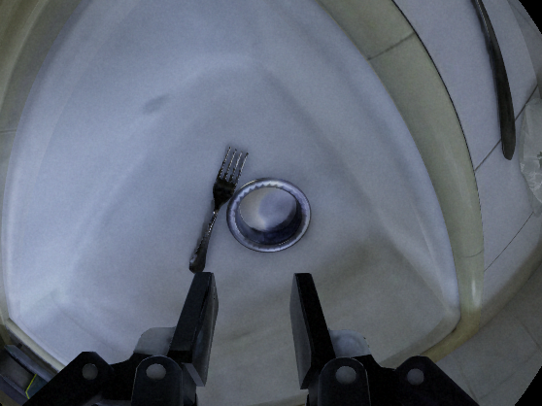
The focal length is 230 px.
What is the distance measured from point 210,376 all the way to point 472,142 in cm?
57.4

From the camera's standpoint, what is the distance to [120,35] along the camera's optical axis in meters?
0.089

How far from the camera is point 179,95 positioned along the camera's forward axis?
20.0 centimetres

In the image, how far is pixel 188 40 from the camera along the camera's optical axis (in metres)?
0.134

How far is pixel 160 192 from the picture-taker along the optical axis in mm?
271

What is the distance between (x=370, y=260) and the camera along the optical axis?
0.328 meters

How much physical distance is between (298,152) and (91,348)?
24.90 inches

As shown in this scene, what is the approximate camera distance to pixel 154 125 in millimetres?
213

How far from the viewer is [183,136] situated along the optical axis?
9.51 inches

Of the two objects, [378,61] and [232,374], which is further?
[232,374]

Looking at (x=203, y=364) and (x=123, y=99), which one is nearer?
(x=203, y=364)

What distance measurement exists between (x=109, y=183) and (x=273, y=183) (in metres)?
0.209

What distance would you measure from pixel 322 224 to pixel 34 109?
1.087ft

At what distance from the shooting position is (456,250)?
128mm

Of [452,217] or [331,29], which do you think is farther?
[452,217]

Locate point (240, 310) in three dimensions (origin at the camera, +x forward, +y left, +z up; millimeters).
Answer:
(369, 52, -191)

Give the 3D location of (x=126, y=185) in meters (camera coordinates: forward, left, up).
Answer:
(0.254, 0.189, 0.023)

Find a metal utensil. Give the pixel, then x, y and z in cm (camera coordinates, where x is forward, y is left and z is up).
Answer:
(508, 152), at (7.9, -14.3, 2.9)
